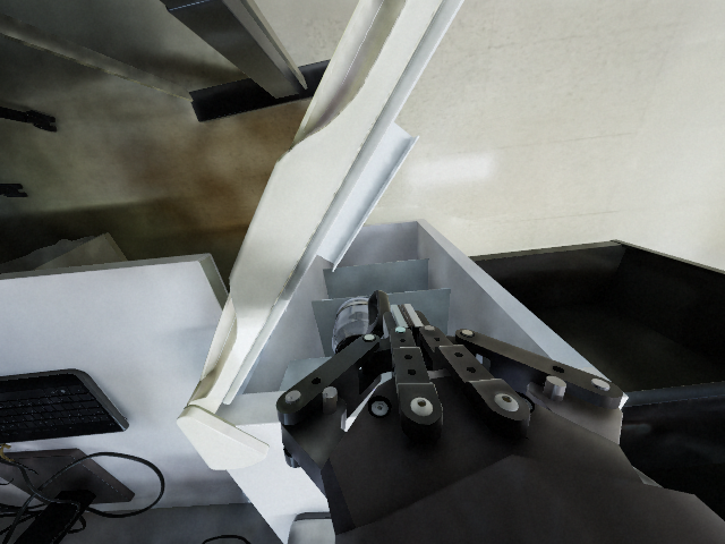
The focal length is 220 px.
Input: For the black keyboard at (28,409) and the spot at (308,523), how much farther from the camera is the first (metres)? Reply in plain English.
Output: 0.071 m, approximately.
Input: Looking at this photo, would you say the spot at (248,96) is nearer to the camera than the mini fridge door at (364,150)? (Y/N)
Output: N
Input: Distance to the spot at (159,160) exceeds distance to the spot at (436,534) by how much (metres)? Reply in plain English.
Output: by 0.834 m
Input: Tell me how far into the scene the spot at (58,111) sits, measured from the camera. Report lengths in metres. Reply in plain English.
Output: Looks like 0.793 m.
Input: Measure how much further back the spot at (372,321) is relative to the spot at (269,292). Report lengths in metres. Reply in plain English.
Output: 0.358 m farther.
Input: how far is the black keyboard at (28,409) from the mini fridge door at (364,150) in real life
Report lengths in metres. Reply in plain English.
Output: Approximately 0.764 m.
